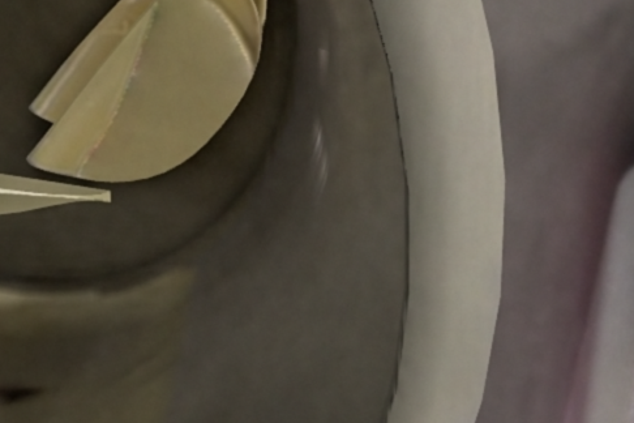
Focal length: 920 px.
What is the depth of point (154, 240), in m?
0.31
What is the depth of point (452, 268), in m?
0.10
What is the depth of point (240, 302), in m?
0.26
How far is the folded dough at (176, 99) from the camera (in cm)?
28.1
